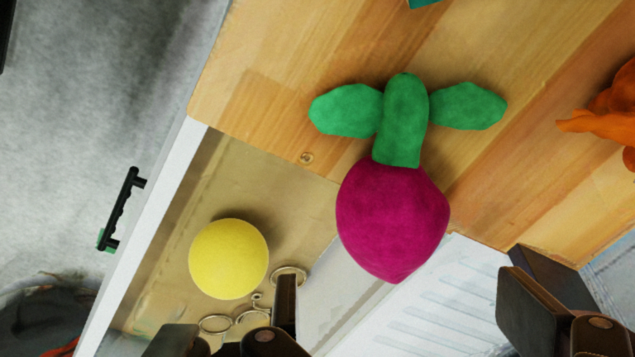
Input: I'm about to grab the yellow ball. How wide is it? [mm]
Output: 60 millimetres
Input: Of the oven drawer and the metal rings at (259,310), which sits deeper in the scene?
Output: the oven drawer
